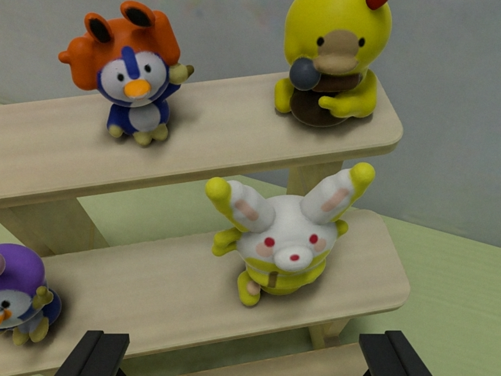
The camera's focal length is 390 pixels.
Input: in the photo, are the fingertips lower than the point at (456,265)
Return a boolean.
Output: True.
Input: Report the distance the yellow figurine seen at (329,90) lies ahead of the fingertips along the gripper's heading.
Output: 5.2 cm.
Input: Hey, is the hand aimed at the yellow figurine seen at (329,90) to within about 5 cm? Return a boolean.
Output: False
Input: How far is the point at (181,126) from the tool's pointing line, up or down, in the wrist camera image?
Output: 5.8 cm up.
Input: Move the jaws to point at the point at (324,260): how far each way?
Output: 3.1 cm to the right, then 0.9 cm up.
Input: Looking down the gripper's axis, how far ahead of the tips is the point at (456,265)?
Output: 15.6 cm.
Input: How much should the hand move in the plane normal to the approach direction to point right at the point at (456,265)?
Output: 15.4 cm to the right, then 5.8 cm down.
